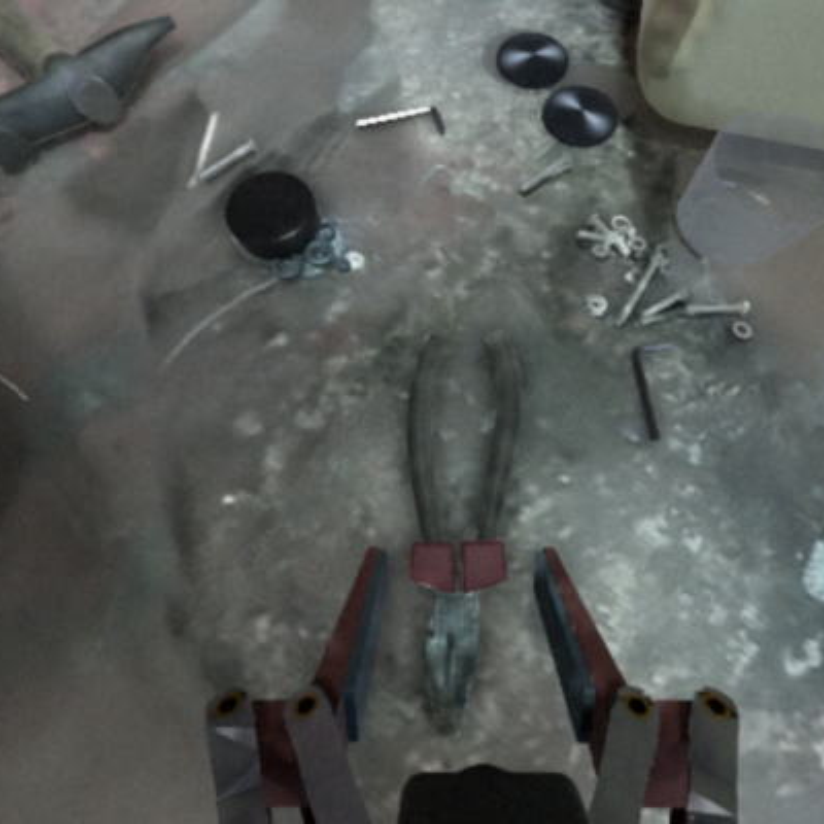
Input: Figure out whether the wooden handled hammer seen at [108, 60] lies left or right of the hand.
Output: left
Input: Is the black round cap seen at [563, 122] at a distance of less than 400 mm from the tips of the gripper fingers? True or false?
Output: true
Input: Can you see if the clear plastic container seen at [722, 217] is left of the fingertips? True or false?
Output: false
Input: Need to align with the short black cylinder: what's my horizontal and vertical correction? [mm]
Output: left: 103, up: 153
